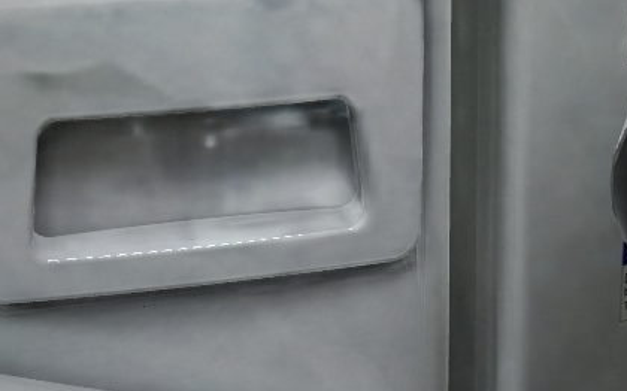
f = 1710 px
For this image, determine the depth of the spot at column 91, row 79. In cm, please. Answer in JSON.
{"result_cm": 50}
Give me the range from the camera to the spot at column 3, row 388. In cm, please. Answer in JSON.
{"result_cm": 51}
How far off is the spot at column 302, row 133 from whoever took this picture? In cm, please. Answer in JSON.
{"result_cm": 53}
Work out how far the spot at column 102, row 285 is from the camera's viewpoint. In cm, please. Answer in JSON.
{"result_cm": 52}
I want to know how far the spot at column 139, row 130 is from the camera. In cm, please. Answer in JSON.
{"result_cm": 52}
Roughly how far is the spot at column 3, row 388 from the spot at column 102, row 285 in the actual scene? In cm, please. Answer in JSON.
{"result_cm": 4}
